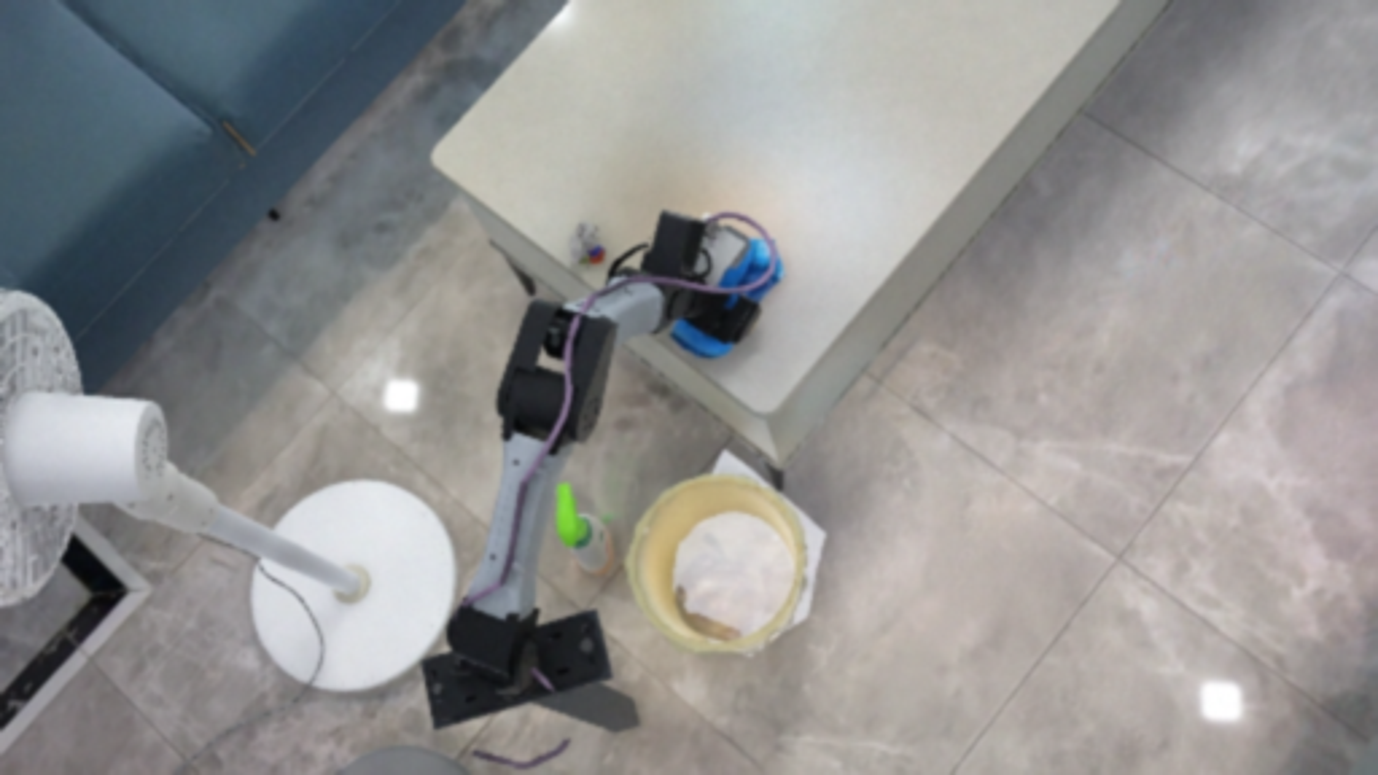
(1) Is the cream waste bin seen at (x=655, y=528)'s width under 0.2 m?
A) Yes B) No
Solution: B
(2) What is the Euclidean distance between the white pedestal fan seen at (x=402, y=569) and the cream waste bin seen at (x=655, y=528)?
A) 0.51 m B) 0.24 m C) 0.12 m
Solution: A
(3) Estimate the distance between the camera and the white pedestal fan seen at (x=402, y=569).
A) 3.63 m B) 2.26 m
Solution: B
